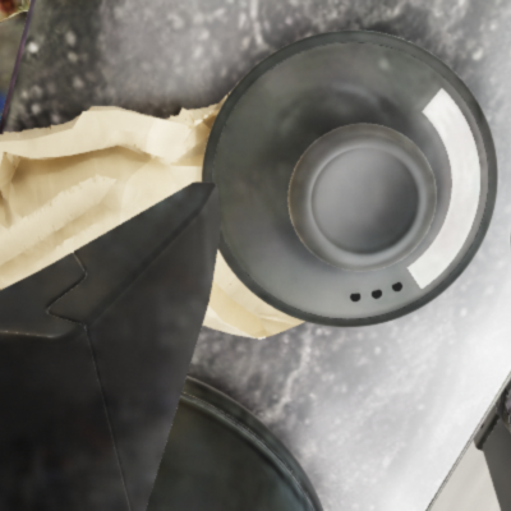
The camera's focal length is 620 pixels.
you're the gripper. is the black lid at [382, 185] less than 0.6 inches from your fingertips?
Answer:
no
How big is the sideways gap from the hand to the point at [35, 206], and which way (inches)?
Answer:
Looks like 3.2 inches to the left.
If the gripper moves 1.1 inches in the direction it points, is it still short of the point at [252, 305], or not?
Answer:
yes
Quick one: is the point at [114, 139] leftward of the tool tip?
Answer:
yes
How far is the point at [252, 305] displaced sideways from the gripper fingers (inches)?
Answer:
Just about 1.2 inches to the left.
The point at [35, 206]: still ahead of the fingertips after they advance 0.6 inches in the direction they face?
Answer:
yes
